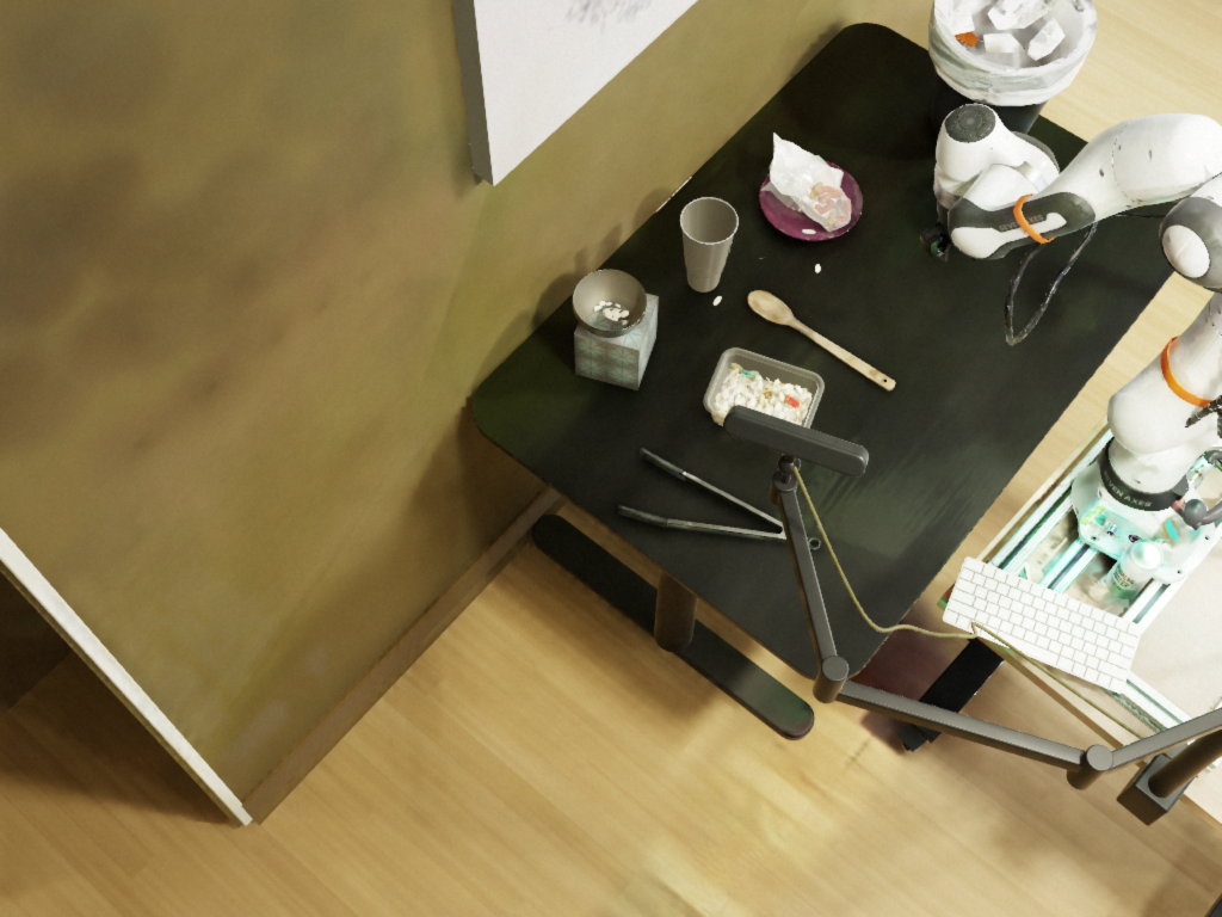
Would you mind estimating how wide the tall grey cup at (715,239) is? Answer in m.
0.08 m
